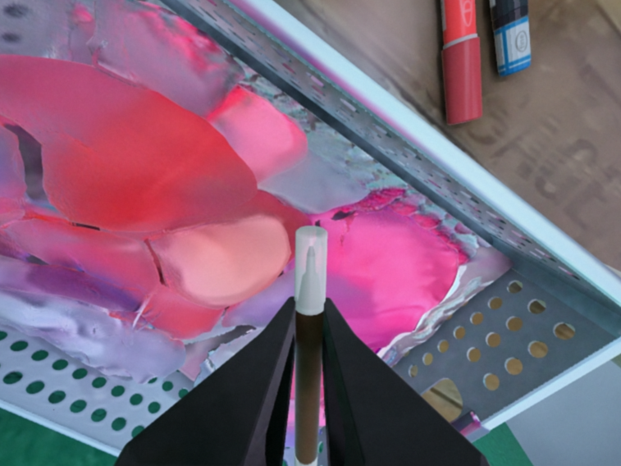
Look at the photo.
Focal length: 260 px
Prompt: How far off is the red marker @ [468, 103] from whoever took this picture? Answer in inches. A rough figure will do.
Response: 6 in

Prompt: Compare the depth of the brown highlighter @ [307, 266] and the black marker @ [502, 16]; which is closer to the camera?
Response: the brown highlighter

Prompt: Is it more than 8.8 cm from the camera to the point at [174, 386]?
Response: yes

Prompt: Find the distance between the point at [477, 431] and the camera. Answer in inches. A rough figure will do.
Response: 5 in

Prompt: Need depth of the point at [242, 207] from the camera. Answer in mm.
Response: 130 mm

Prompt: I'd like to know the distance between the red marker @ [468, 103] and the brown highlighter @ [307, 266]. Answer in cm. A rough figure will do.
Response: 15 cm

